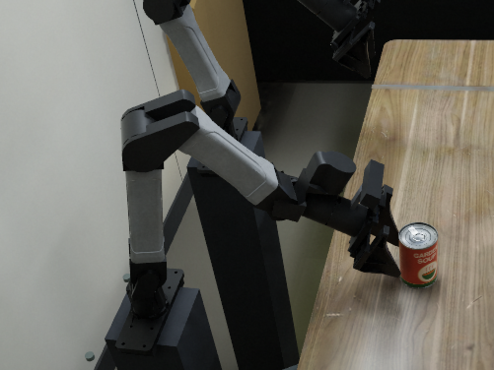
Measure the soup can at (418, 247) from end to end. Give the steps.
Actual span ~ 11.9 cm
Edge pixels: (418, 222), (418, 289)
Apparent span = 289 - 222 = 67 px
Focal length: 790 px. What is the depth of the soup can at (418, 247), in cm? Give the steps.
Distance from the camera = focal length * actual span / apparent span = 790 * 11.9 / 67 = 140.3 cm
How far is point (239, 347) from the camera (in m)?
2.201
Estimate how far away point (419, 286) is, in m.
1.399
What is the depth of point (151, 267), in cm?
133.8
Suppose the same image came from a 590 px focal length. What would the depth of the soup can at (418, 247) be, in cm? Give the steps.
Distance from the camera = focal length * actual span / apparent span = 590 * 11.9 / 67 = 104.8 cm
